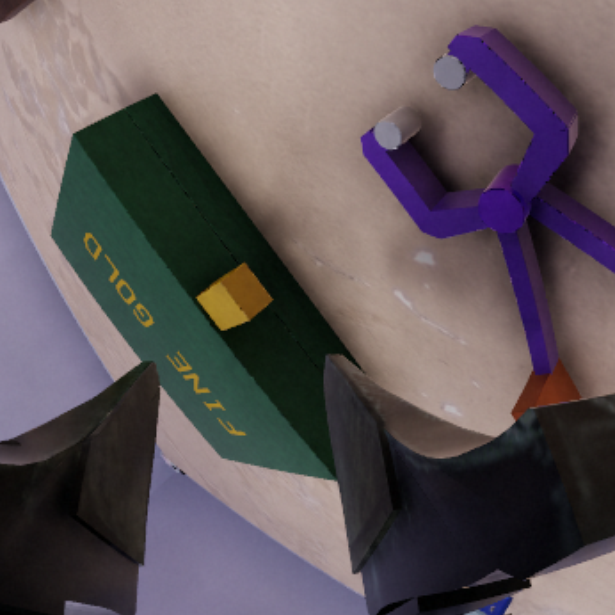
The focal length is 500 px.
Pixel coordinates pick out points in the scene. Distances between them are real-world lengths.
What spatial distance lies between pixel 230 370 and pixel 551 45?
15.8 cm

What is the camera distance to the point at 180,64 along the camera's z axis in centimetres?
16.5

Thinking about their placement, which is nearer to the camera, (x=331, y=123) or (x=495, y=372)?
(x=331, y=123)

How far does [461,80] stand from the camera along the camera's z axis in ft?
0.309

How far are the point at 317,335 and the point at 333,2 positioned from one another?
0.128 meters

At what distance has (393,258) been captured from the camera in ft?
0.526

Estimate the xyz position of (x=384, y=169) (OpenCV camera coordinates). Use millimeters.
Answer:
(20, -35, 124)

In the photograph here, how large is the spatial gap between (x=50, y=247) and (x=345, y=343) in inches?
14.86

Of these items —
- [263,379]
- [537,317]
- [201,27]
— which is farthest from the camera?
[263,379]

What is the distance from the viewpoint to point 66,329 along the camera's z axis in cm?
58.7

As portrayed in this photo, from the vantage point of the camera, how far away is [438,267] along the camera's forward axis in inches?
5.91

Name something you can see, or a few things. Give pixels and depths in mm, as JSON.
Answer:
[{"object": "case", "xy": [258, 354], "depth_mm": 187}]

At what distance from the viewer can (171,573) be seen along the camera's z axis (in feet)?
2.083

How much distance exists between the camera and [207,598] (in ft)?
1.952

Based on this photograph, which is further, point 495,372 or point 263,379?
point 263,379

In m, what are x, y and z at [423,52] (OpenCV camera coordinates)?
(0.030, -0.061, 0.108)

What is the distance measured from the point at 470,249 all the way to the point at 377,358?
7.5 centimetres

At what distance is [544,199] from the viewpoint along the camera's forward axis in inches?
4.08
